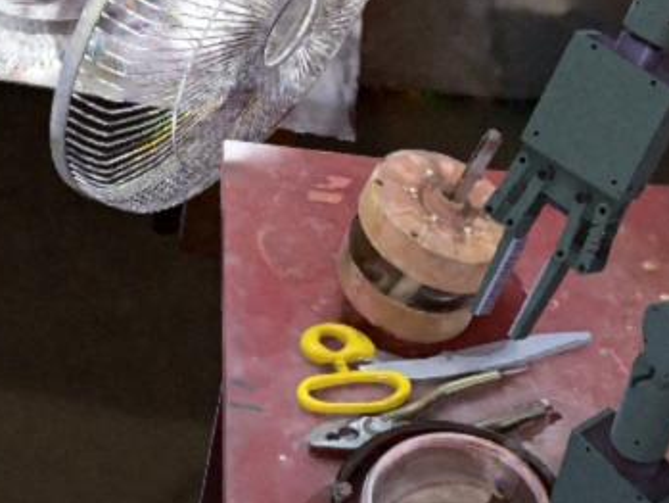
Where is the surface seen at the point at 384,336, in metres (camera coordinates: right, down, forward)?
(0.041, 0.070, 2.823)

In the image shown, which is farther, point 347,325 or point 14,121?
point 14,121

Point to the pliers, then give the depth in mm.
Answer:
(336,450), 2714 mm

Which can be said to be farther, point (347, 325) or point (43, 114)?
point (43, 114)

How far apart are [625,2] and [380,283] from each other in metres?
1.562

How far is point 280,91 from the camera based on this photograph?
3.176 m

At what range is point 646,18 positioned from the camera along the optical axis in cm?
249.5

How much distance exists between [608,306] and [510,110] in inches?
48.91

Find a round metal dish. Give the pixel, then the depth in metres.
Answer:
(436, 488), 2.714 metres

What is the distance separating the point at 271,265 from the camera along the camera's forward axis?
285.9 cm

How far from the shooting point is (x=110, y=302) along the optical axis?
3.804m

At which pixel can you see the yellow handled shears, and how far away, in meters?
[462,359], 2.807 meters

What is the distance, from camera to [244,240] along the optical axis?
113.17 inches

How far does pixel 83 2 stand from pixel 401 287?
2.334 feet

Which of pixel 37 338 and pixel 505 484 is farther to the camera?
pixel 37 338

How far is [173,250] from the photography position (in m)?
3.871

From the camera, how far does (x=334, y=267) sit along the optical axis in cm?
286.8

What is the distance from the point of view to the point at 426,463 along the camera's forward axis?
8.925ft

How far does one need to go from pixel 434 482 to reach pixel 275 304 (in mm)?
221

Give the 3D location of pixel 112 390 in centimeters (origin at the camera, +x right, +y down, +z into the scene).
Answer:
(-24.1, 15.1, 371.7)
